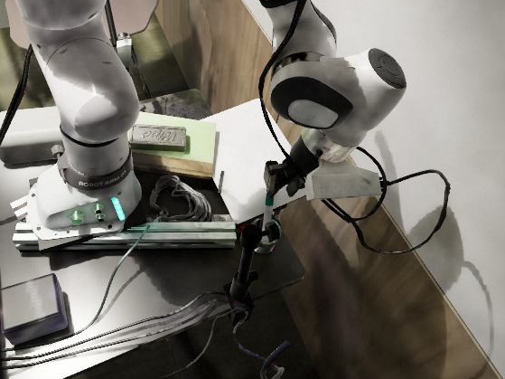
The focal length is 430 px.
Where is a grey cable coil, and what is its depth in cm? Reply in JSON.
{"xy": [160, 184], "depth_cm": 97.2}
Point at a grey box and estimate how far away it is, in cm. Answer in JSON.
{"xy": [37, 307], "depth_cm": 73.2}
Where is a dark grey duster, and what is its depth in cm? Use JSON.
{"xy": [146, 132], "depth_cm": 96.4}
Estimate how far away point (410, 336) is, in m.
1.013
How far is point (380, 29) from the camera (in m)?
0.897
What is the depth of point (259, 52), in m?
1.482
